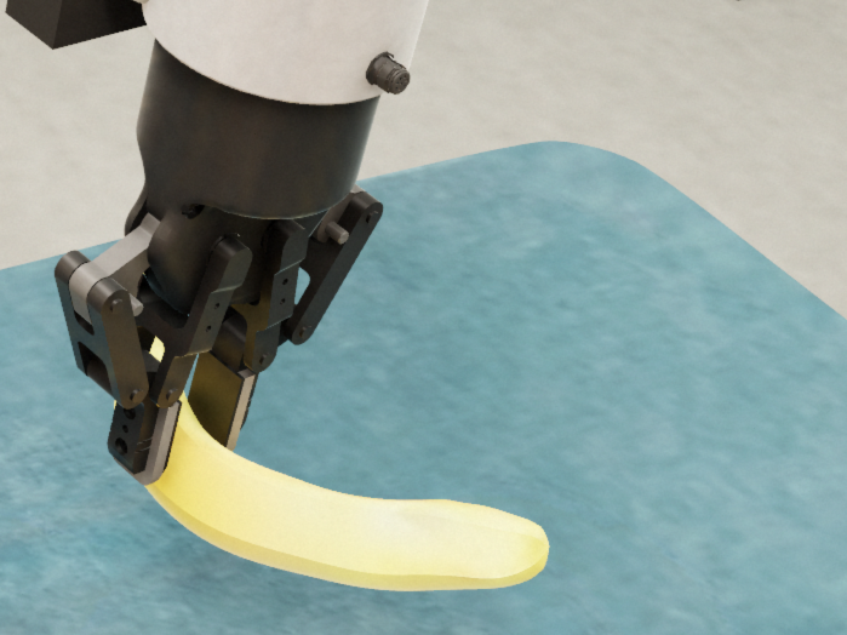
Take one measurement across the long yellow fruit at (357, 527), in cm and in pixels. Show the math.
Actual size ≈ 12.7 cm
Endpoints: (169, 457), (510, 585)
Apparent size = √((510 - 169)² + (585 - 457)²) = 364 px
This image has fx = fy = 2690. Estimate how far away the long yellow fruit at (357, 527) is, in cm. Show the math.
Depth = focal length × actual size / apparent size = 2690 × 12.7 / 364 = 93.9 cm
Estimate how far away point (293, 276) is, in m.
0.919
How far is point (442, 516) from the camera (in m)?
0.928
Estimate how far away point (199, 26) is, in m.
0.820
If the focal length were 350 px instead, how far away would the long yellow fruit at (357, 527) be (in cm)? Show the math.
Depth = focal length × actual size / apparent size = 350 × 12.7 / 364 = 12.2 cm
